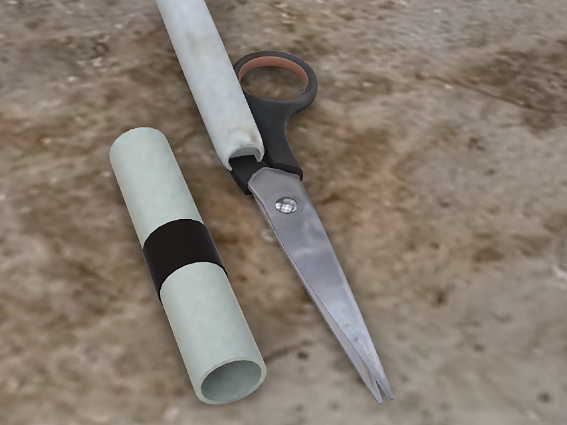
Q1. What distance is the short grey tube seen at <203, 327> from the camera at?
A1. The range from the camera to the short grey tube seen at <203, 327> is 24.0 cm.

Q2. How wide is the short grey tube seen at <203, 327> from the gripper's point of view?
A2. The width of the short grey tube seen at <203, 327> is 1.9 cm.

